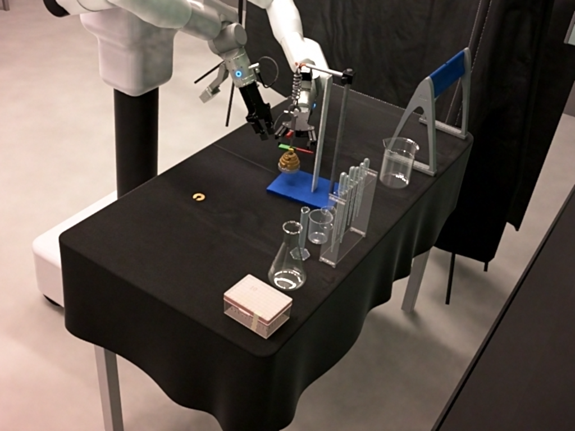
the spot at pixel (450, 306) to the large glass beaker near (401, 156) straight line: 1.01 m
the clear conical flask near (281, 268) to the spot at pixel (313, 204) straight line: 0.32 m
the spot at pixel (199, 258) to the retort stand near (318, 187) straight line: 0.41 m
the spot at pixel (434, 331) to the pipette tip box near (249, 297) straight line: 1.28 m
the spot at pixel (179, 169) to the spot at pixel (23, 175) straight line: 1.52 m
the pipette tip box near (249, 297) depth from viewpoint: 1.31 m
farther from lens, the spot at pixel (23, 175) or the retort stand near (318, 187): the spot at pixel (23, 175)
